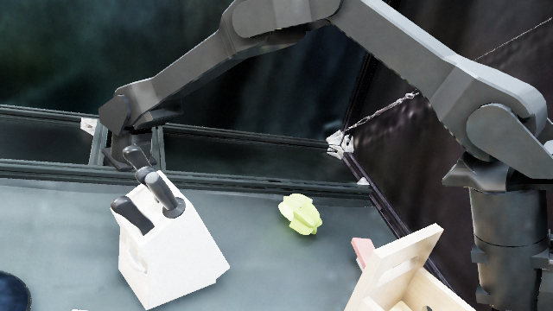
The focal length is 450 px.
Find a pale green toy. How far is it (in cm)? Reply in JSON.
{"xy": [303, 218], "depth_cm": 65.3}
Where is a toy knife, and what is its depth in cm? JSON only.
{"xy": [133, 215], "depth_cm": 41.8}
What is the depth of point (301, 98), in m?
0.89
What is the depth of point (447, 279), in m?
0.64
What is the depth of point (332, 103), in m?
0.93
